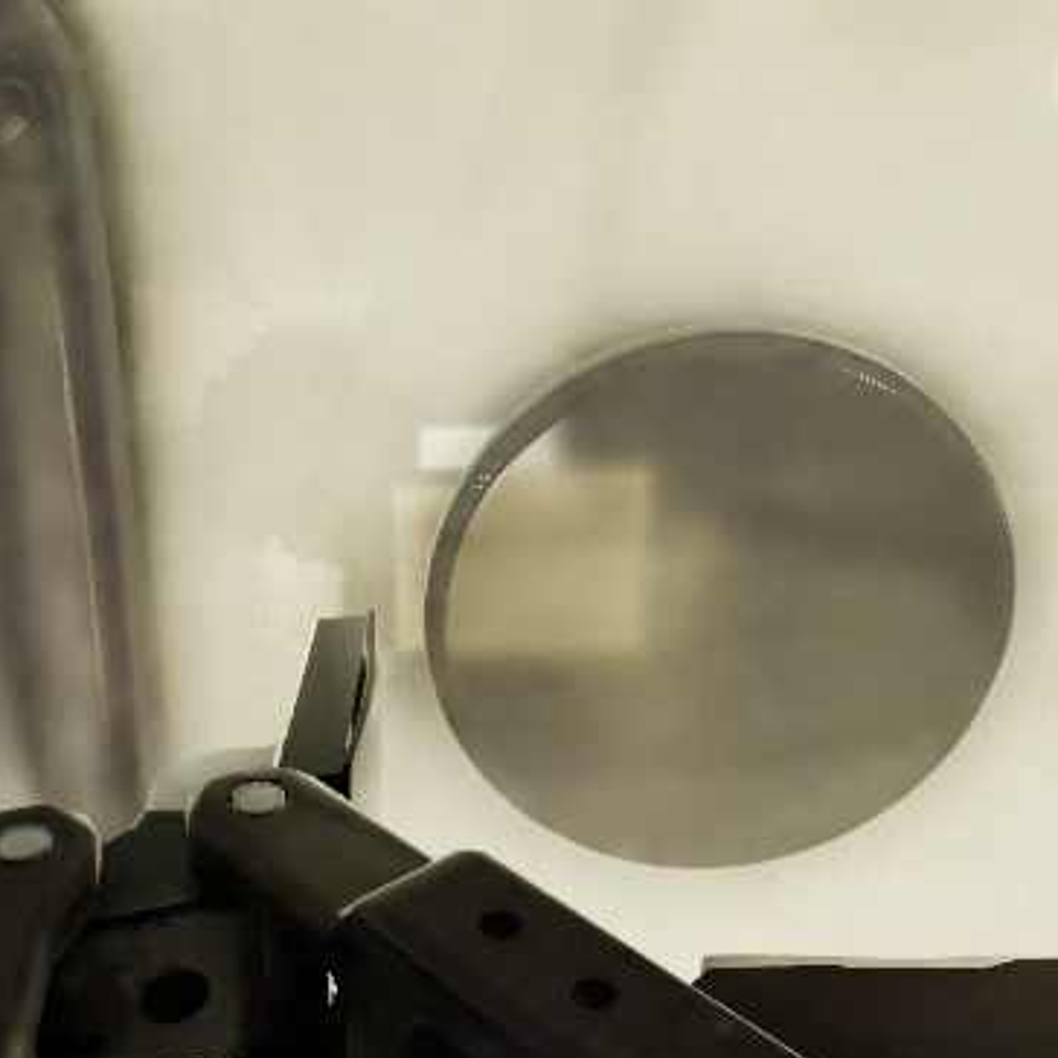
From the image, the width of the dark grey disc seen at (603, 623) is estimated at 71 mm.
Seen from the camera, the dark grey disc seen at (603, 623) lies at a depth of 166 mm.
